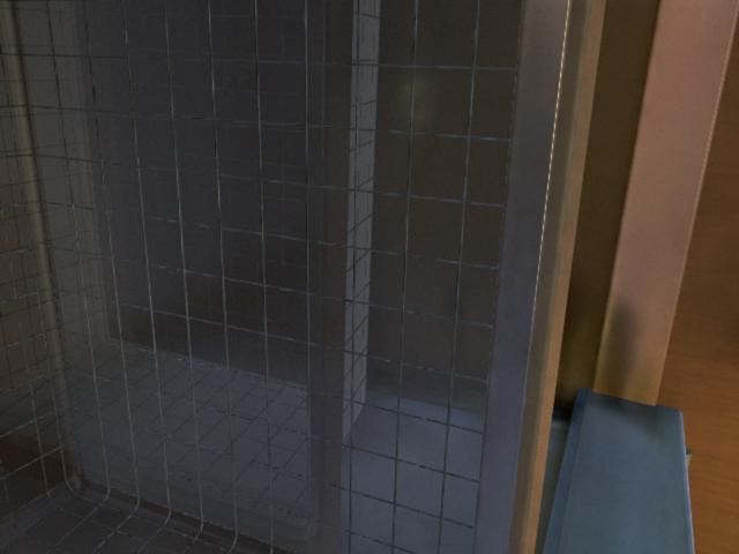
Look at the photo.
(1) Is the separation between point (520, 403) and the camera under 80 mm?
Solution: no
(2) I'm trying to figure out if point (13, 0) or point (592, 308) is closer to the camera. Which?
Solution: point (13, 0)
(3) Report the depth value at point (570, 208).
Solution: approx. 167 mm
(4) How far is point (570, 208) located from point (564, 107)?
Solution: approx. 28 mm
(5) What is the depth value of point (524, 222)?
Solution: approx. 159 mm
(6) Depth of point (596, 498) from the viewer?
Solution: approx. 664 mm
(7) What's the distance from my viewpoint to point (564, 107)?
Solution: approx. 150 mm
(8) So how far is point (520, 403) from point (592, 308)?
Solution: approx. 719 mm
